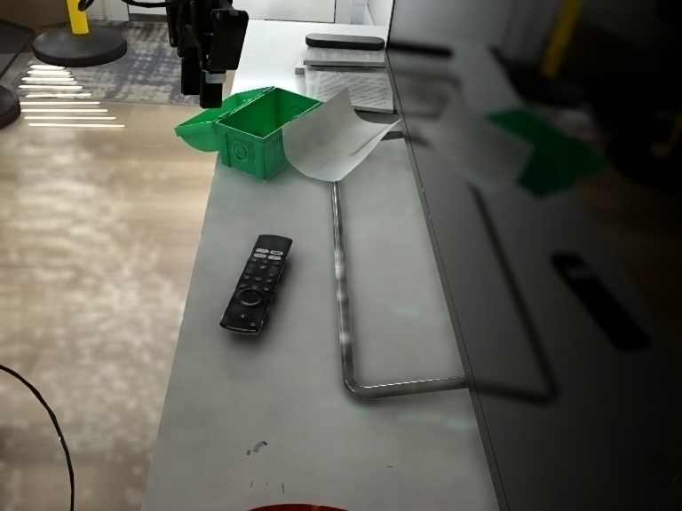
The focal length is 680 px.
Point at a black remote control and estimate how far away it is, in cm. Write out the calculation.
Position in the image: (256, 288)
Opposite edges: (239, 277), (274, 290)
Size in pixels = √((274 - 239)² + (290 - 277)²) = 37 px
Physical size ≈ 4.0 cm
Distance from the camera = focal length · physical size / size in pixels = 680 · 4.0 / 37 = 73.5 cm
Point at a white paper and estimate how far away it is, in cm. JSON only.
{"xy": [321, 153], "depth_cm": 91.1}
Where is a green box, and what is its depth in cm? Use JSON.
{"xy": [272, 108], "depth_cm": 96.2}
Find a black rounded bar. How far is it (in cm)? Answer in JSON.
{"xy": [314, 41], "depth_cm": 116.6}
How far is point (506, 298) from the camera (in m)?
0.49
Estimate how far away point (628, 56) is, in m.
0.34
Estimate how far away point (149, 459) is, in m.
1.24
